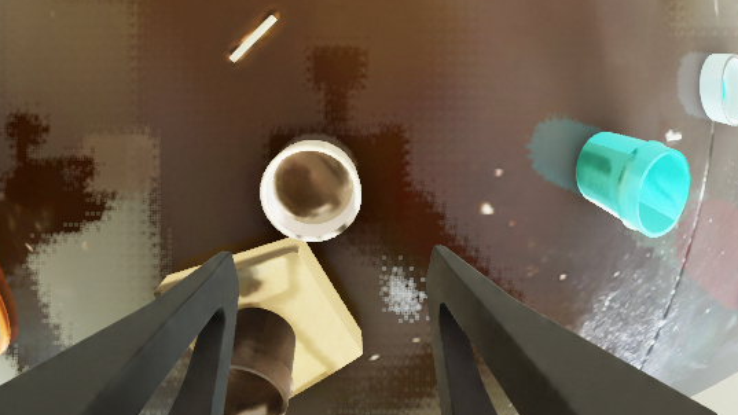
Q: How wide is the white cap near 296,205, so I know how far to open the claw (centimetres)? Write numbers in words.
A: Four centimetres
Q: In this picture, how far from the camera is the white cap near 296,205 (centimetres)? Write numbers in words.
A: Fourteen centimetres
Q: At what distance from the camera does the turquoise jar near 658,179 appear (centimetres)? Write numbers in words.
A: Eleven centimetres
